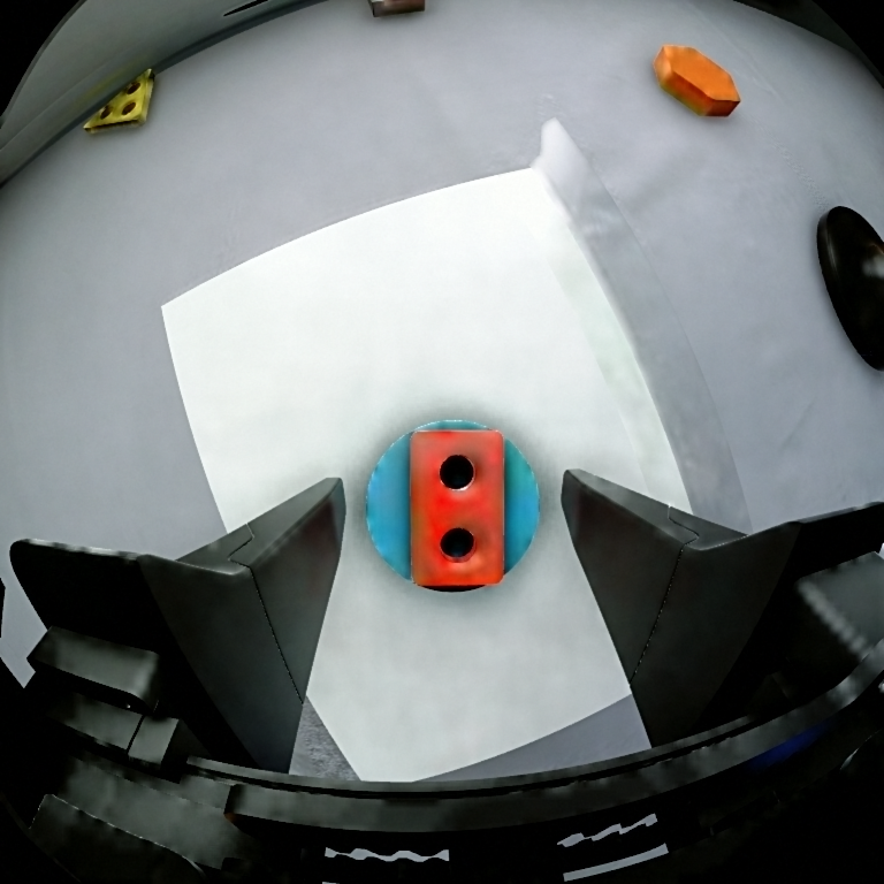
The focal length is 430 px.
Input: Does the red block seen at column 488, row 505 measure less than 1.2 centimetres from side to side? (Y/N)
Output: N.
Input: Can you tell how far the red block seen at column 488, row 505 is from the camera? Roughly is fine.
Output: 12 centimetres.
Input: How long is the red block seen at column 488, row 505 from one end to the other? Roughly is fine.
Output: 4 centimetres.
